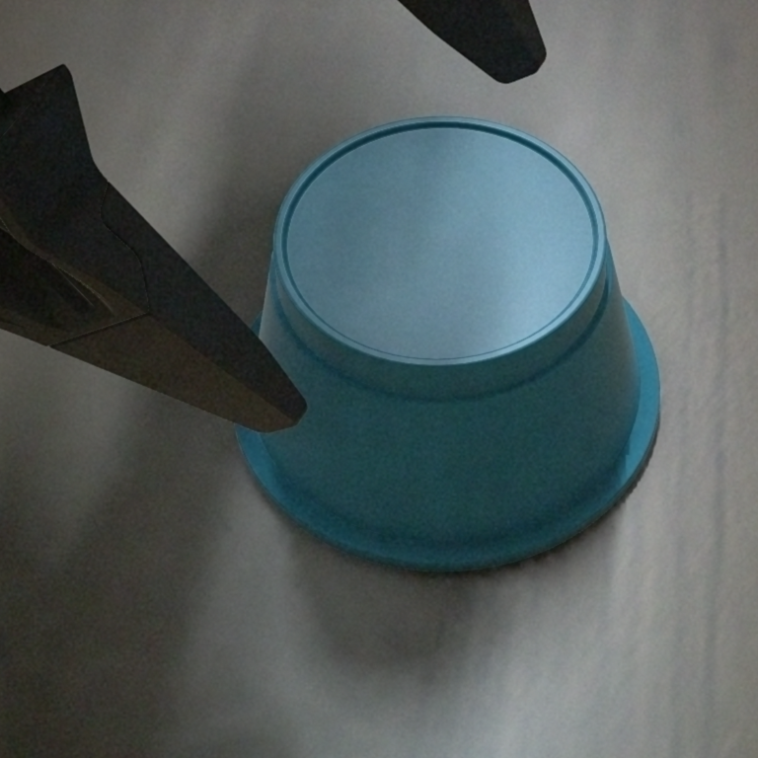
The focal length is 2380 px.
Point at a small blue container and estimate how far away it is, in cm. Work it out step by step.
Pixel: (439, 459)
Opposite edges: (420, 570), (497, 123)
Size in pixels = √((497 − 420)² + (570 − 123)²) = 454 px
Actual size ≈ 7.7 cm
Distance = focal length × actual size / size in pixels = 2380 × 7.7 / 454 = 40.4 cm
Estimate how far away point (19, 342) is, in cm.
43.0
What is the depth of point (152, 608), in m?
0.395
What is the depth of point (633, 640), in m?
0.391
